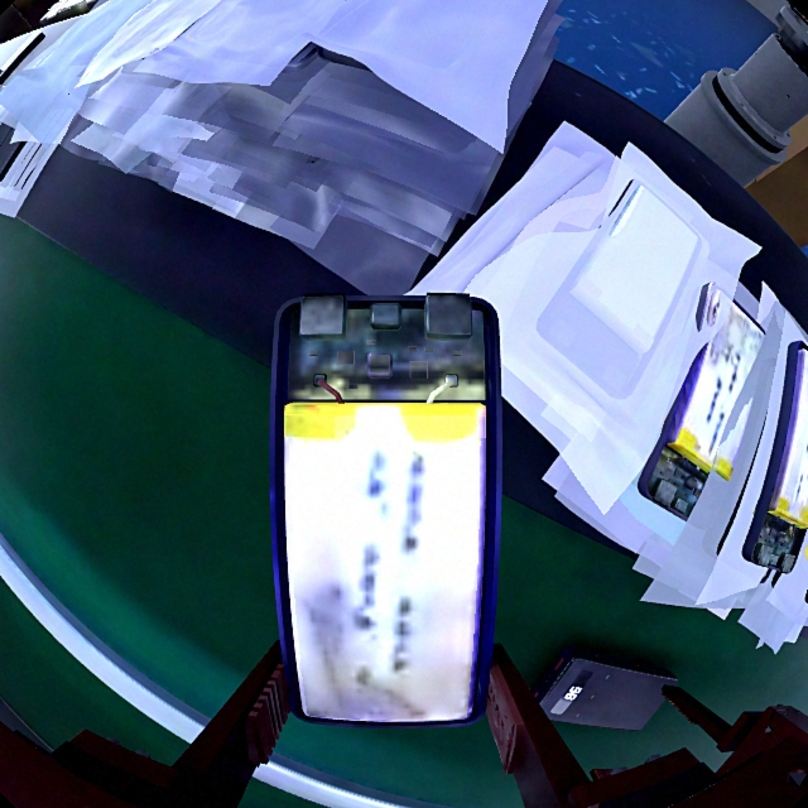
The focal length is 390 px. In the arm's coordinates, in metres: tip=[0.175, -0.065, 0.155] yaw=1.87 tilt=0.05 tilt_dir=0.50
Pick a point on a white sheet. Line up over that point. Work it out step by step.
White sheet: pixel (575, 357)
Where the gripper would land: (393, 553)
Offset right in the image ≈ 0.092 m
Offset up in the image ≈ 0.117 m
Image right, in the arm's axes = (cos(yaw), sin(yaw)) = (cos(1.87), sin(1.87)) = (-0.295, 0.956)
Image up, in the arm's axes = (-sin(yaw), cos(yaw)) = (-0.956, -0.295)
Move = offset right * image right + offset up * image up = 0.092 * (-0.295, 0.956) + 0.117 * (-0.956, -0.295) = (-0.139, 0.053) m
Target = tip + move = (0.175, -0.065) + (-0.139, 0.053) = (0.036, -0.012) m
Distance to move = sqrt((-0.139)^2 + 0.053^2) = 0.149 m
Already lined up (within 0.02 m)? 0.149 >= 0.02, so no
